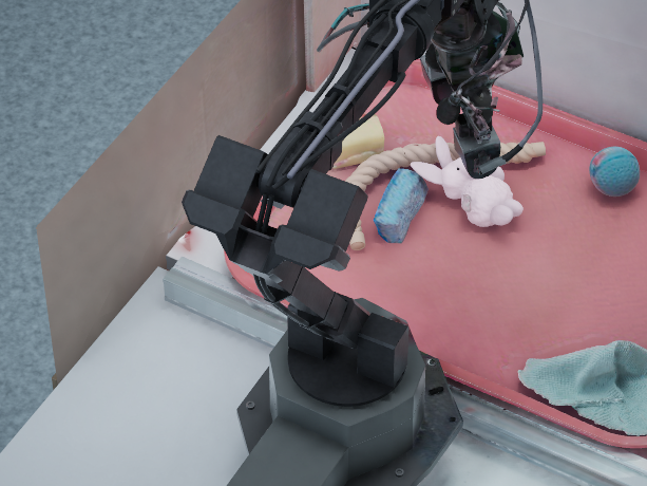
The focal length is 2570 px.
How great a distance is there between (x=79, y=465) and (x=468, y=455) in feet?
0.981

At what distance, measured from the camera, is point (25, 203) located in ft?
10.374

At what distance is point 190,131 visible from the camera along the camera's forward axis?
2.080 meters

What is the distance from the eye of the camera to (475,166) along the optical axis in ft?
6.189

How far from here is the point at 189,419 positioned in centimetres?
200.2

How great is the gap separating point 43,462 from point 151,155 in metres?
0.257

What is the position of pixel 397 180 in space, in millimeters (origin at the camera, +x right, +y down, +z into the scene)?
(61, -52, 2115)

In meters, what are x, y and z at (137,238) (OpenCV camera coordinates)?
(-0.150, -0.004, 2.067)

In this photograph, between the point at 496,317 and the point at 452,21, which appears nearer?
the point at 452,21

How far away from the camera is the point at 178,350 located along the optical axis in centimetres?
205.1

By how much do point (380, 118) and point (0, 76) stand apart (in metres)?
1.221

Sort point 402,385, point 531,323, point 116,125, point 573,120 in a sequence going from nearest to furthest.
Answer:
point 402,385, point 531,323, point 573,120, point 116,125

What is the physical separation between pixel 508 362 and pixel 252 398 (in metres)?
0.209

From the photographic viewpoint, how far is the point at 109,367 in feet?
6.692

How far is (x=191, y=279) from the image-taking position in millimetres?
2067

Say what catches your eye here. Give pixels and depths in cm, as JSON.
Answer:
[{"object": "pink bunny", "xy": [487, 211], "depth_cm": 208.9}, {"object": "blue sponge", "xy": [393, 203], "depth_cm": 209.7}, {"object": "blue ball", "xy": [621, 167], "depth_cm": 209.8}, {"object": "teal cloth", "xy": [608, 399], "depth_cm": 197.8}]

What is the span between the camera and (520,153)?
2138 mm

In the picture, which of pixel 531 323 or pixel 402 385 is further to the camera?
pixel 531 323
